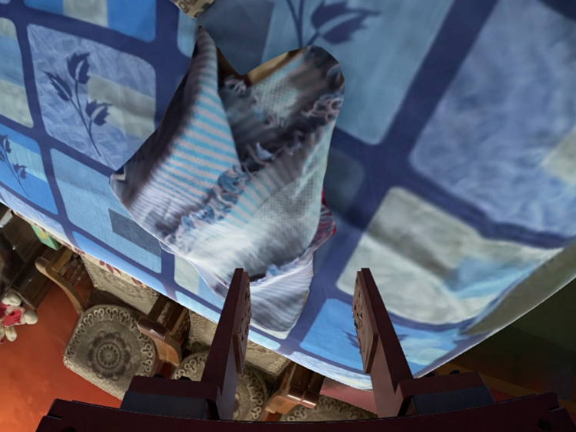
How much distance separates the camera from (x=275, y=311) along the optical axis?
20.02 inches

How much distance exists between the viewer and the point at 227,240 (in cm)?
39.5

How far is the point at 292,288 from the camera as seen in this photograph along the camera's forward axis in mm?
481

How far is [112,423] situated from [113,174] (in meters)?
0.35

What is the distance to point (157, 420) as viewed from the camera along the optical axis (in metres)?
0.08

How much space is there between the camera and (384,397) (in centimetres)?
10.8

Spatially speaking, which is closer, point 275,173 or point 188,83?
point 188,83

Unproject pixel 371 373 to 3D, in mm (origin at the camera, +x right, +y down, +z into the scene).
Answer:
(31, 58, 128)

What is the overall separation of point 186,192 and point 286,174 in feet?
0.30

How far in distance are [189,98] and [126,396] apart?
0.819ft

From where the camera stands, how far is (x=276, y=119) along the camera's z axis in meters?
0.31

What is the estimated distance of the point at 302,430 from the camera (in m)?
0.08

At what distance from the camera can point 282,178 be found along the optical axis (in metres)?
0.34

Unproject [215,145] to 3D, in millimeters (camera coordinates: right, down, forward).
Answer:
(-60, -59, 304)

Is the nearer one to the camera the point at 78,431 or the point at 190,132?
the point at 78,431

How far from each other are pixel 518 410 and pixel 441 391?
2.3 centimetres

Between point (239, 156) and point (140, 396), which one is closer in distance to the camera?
point (140, 396)

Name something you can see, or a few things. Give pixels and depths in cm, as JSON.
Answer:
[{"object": "striped shirt", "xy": [236, 144], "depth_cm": 31.4}]
